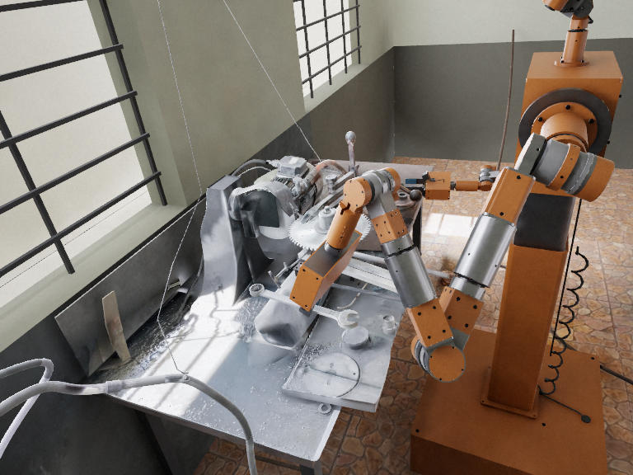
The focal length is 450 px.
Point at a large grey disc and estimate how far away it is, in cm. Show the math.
Position in the image: (344, 370)
Edges: (305, 370), (359, 378)
Size in pixels = sqrt((359 - 305)^2 + (378 - 370)^2) = 55 px
Physical size: about 13.8 cm
Distance = focal length * physical size / size in pixels = 450 * 13.8 / 55 = 112.9 cm
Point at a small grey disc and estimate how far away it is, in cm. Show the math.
Position in the image: (361, 334)
Edges: (342, 337), (368, 337)
Size in pixels = 368 - 342 = 26 px
Physical size: about 6.7 cm
Distance = focal length * physical size / size in pixels = 450 * 6.7 / 26 = 116.0 cm
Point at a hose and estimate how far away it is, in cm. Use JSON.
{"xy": [134, 382], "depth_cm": 75.0}
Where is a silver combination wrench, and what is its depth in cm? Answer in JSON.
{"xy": [343, 319], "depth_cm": 85.5}
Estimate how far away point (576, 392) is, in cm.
153.7
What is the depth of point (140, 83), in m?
1.299
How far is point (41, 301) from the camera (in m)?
1.111
